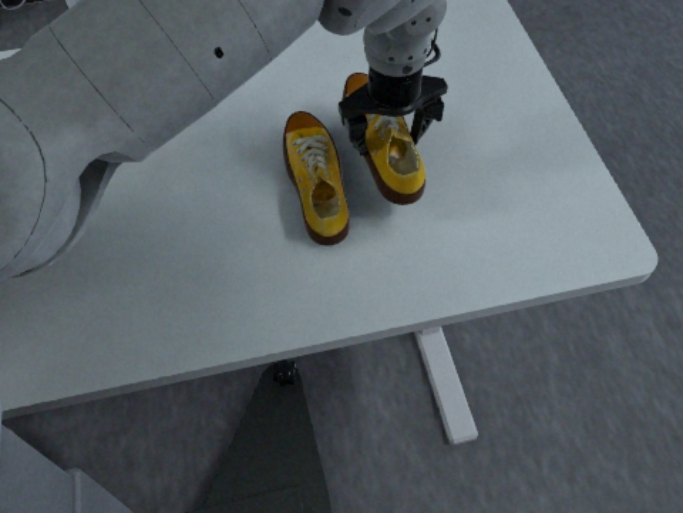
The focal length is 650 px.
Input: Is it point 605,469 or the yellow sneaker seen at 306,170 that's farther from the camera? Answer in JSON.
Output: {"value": "point 605,469"}
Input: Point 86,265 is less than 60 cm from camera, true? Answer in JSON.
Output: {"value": false}
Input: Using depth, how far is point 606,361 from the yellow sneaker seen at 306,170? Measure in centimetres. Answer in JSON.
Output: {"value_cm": 107.7}
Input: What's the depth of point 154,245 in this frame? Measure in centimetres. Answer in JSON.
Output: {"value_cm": 93.6}
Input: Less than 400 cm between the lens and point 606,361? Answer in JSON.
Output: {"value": true}
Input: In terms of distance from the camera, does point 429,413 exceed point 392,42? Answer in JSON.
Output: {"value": true}
